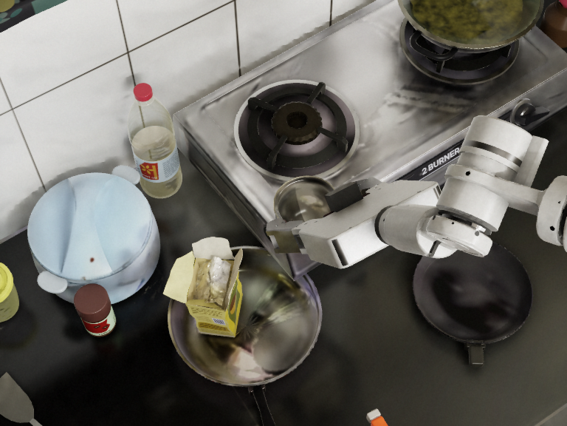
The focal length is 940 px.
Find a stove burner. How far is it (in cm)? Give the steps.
Pixel: (284, 162)
Endpoints: (248, 137), (345, 118)
Size in pixels = sqrt((345 - 248)^2 + (137 - 118)^2) = 99 px
True size: about 16.8 cm
Depth = focal length * true size / size in pixels = 940 * 16.8 / 99 = 159.5 cm
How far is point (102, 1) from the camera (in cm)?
137.3
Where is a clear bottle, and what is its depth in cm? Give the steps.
Pixel: (156, 176)
Endpoints: (132, 151), (176, 142)
Size in pixels = sqrt((176 - 132)^2 + (151 - 142)^2) = 45 px
True size: about 7.6 cm
Depth = focal length * true size / size in pixels = 940 * 7.6 / 45 = 158.8 cm
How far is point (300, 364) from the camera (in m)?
1.529
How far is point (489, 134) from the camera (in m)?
0.920
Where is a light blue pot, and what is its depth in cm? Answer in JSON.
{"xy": [118, 283], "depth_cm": 152.8}
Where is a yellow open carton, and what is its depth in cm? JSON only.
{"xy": [218, 325], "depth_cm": 151.2}
